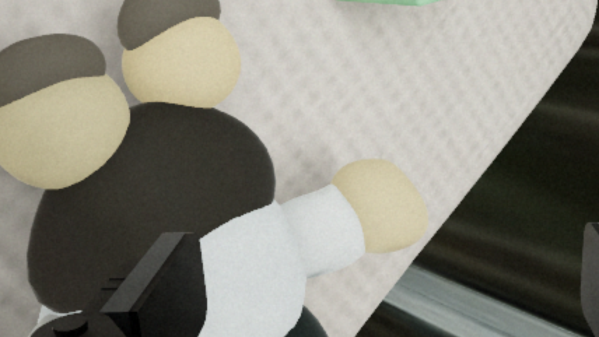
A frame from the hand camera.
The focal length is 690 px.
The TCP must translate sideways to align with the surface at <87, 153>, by eighty-five millimetres to the left.
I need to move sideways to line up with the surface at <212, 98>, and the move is fifty-eight millimetres to the left.
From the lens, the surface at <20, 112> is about one hundred eighty-four millimetres away.
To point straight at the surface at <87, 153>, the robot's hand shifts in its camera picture up.
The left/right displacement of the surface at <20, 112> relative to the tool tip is ninety-nine millimetres to the left.
